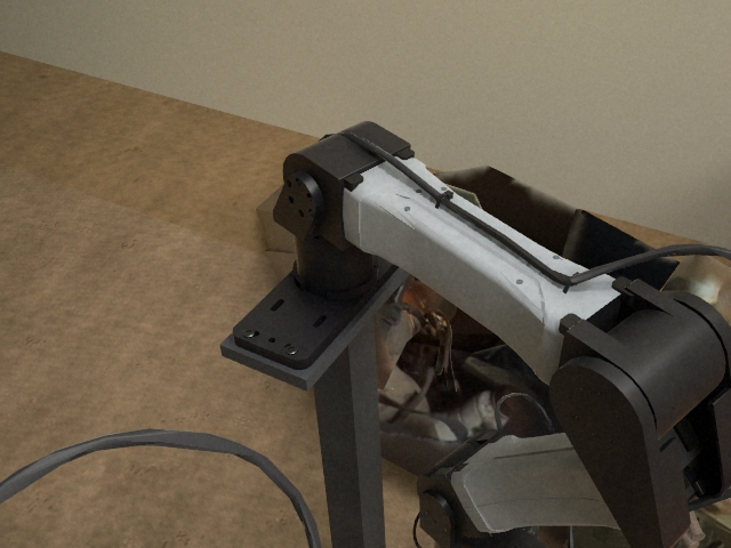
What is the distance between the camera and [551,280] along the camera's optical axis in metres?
0.511

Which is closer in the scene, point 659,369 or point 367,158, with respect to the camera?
point 659,369

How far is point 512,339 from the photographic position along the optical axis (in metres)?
0.530

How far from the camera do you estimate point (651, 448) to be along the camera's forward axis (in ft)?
1.473

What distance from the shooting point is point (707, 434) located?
20.47 inches

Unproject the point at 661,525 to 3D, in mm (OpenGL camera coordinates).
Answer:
(160, -136, -467)

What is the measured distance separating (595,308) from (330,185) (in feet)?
0.667

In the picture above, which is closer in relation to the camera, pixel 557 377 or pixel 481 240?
pixel 557 377

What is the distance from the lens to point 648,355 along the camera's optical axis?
1.505ft

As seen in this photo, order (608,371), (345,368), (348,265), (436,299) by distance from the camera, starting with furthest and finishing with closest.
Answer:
1. (436,299)
2. (345,368)
3. (348,265)
4. (608,371)

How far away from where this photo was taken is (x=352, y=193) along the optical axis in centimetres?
58.8

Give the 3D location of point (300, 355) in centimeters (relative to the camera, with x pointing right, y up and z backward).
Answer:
(-4.7, -6.0, -64.5)

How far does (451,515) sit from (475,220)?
0.253m

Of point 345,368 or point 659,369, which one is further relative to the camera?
point 345,368

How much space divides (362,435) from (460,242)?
0.328 metres

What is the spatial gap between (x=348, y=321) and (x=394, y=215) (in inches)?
5.50

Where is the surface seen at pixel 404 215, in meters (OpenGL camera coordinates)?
(0.026, 0.038, -0.567)

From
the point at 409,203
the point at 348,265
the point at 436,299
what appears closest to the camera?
the point at 409,203

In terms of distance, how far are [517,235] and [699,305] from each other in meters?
0.118

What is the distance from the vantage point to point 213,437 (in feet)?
1.085

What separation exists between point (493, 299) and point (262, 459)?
0.745 ft

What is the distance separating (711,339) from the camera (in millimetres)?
476

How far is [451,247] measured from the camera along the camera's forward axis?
0.543 metres
